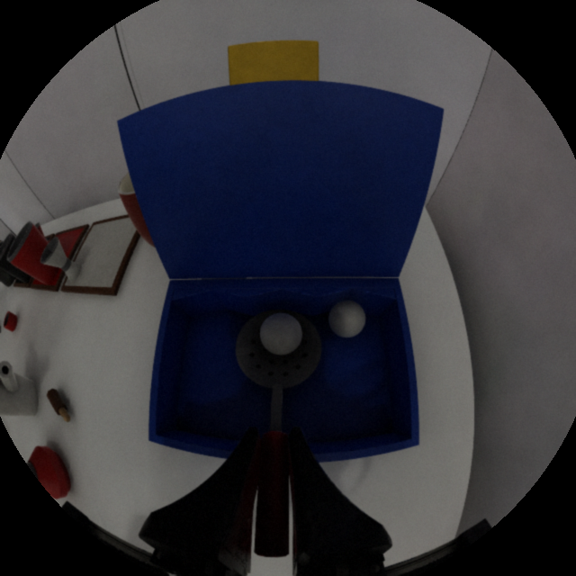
which is deeper the pale grey ball @ 346,312 or the red tin @ 49,274
Return JSON.
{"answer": "red tin"}
Estimate the distance between the camera and the white mat @ 104,247. (in centimeters) Return JSON.
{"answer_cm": 22.3}
Kindly provide the distance between the pale grey ball @ 346,312 and the white mat @ 104,247. (in centimeters) Return JSON.
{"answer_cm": 31.4}
